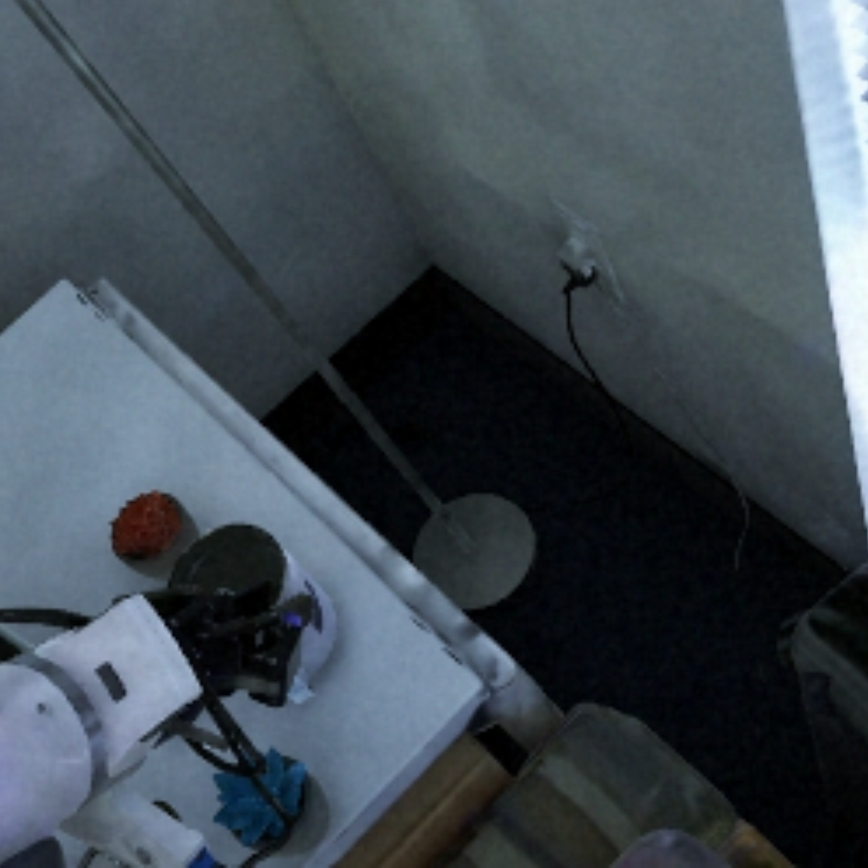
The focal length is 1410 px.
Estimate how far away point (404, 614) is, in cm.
100.5
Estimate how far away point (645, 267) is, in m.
1.310
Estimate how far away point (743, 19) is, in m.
0.860
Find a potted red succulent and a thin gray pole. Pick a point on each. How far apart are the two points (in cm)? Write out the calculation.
Potted red succulent: pixel (169, 523), depth: about 104.2 cm
Thin gray pole: pixel (495, 544), depth: about 176.5 cm
Offset in the image plane: about 30.5 cm
Depth offset = 176.5 - 104.2 = 72.3 cm
Total distance = sqrt(offset in the image plane^2 + depth offset^2) = sqrt(30.5^2 + 72.3^2) = 78.5 cm
